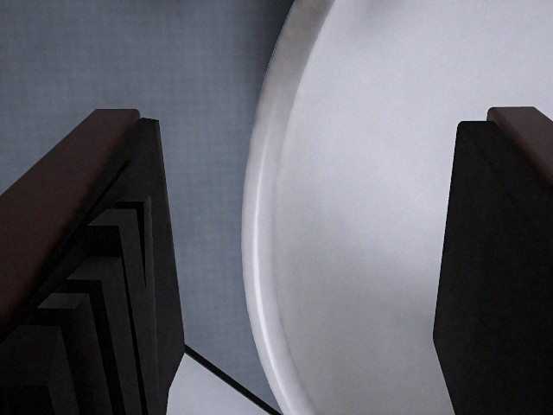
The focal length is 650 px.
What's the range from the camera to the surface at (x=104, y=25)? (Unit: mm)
115 millimeters from the camera.
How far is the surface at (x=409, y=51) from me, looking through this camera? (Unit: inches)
4.6 inches or so.
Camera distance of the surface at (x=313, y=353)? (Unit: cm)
It's roughly 9.6 centimeters from the lens.
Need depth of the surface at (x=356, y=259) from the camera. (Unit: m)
The camera is 0.122 meters from the surface at (x=356, y=259).
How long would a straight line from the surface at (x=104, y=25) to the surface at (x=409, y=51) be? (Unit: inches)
2.2 inches or so.
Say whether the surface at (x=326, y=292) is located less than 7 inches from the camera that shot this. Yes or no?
Yes
